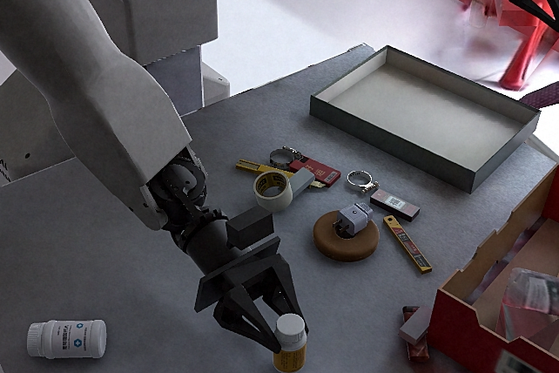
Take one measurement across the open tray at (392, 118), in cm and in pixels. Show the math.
True size ≈ 30.8 cm
Edge pixels: (337, 77), (510, 154)
Apparent size = √((510 − 337)² + (154 − 77)²) = 189 px
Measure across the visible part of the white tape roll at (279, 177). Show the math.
True size ≈ 5.6 cm
Edge pixels: (266, 171), (279, 210)
Apparent size = √((279 − 266)² + (210 − 171)²) = 41 px
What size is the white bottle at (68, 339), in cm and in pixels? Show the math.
True size ≈ 6.9 cm
Edge pixels: (38, 340), (106, 338)
Apparent size = √((106 − 38)² + (340 − 338)²) = 68 px
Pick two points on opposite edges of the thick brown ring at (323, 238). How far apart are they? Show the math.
True size ≈ 8.5 cm
Edge pixels: (313, 228), (377, 247)
Apparent size = √((377 − 313)² + (247 − 228)²) = 67 px
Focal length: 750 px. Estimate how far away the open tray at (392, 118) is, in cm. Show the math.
Depth = focal length × true size / apparent size = 750 × 30.8 / 189 = 122.2 cm
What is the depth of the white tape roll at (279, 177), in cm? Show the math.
Depth = focal length × true size / apparent size = 750 × 5.6 / 41 = 102.4 cm
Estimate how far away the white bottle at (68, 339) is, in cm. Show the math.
Depth = focal length × true size / apparent size = 750 × 6.9 / 68 = 76.1 cm
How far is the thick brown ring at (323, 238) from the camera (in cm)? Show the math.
Depth = focal length × true size / apparent size = 750 × 8.5 / 67 = 95.1 cm
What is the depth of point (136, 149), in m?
0.787
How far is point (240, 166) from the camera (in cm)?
106.9
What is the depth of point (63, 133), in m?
0.810
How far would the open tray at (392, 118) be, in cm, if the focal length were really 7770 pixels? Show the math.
Depth = focal length × true size / apparent size = 7770 × 30.8 / 189 = 1266.2 cm
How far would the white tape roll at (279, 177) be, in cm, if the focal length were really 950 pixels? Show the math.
Depth = focal length × true size / apparent size = 950 × 5.6 / 41 = 129.8 cm
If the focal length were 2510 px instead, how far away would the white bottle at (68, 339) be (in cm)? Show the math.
Depth = focal length × true size / apparent size = 2510 × 6.9 / 68 = 254.7 cm
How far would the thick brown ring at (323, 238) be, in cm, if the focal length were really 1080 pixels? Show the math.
Depth = focal length × true size / apparent size = 1080 × 8.5 / 67 = 137.0 cm
